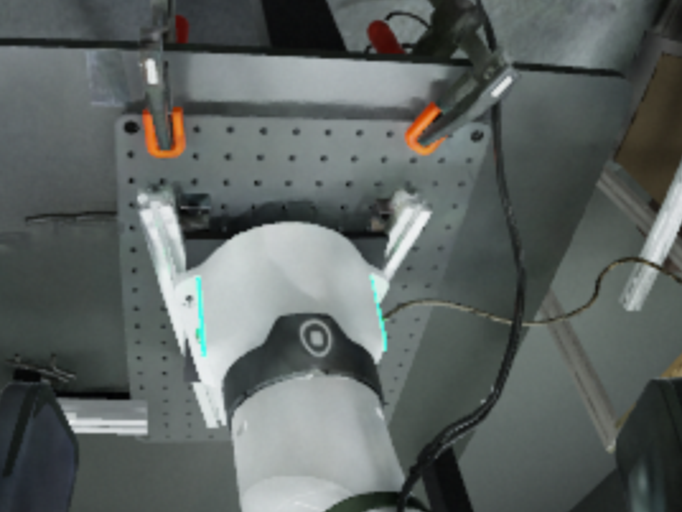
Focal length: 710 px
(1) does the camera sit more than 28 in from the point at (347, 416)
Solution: No
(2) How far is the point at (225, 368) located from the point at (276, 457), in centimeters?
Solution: approx 10.5 cm
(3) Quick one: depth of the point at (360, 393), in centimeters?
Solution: I'd estimate 49.1 cm.
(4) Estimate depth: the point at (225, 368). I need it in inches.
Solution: 20.9 in, roughly.
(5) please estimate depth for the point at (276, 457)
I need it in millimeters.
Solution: Maybe 447 mm.
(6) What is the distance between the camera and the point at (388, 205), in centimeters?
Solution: Roughly 60.4 cm from the viewpoint.
